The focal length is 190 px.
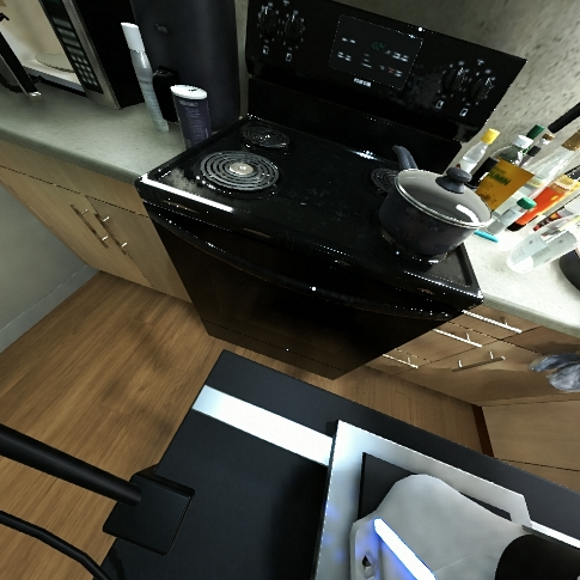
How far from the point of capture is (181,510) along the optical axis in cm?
20.7

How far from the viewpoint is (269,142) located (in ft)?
1.97

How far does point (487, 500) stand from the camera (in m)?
0.23

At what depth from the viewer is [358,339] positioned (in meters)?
0.64

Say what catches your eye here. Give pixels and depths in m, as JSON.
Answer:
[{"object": "dark canister", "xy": [195, 128], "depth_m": 0.554}, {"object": "clear spray bottle", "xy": [526, 261], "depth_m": 0.500}, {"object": "oven door", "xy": [310, 301], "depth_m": 0.553}]

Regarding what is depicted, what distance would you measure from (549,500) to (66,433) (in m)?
1.46

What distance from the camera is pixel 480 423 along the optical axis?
109.6 cm

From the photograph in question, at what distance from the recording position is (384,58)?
1.731 feet

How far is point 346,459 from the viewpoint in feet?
0.76

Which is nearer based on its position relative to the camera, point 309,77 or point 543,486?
point 543,486

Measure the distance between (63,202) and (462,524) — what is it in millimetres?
1272

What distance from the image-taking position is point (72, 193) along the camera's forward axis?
693mm

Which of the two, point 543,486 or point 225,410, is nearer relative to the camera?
point 225,410

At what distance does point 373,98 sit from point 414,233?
0.52m

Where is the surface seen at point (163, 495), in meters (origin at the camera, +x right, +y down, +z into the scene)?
(-0.132, 0.215, 0.211)

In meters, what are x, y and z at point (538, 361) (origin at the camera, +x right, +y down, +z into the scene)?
(0.774, 0.221, 0.593)

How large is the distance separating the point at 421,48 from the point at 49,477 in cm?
188.6

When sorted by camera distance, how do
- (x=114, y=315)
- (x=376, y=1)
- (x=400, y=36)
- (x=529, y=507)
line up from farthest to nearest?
(x=114, y=315) → (x=376, y=1) → (x=400, y=36) → (x=529, y=507)
